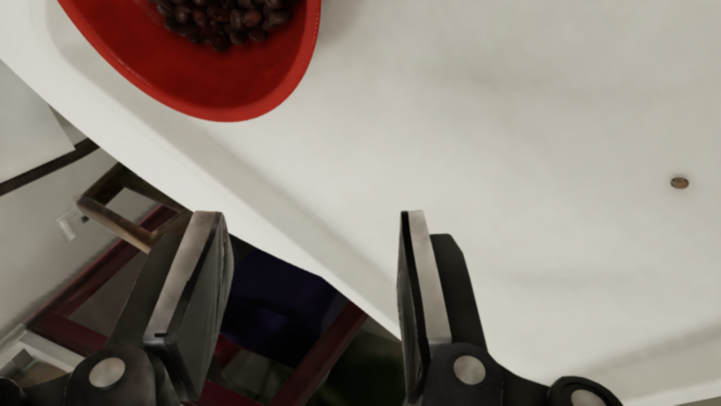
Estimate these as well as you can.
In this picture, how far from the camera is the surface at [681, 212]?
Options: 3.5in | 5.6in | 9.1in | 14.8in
9.1in
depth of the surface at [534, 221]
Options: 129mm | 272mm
272mm
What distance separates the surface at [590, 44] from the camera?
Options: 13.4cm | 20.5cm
20.5cm
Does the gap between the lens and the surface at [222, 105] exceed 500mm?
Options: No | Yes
No
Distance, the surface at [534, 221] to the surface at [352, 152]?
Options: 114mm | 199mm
114mm
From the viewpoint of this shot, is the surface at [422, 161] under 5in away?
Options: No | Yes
No
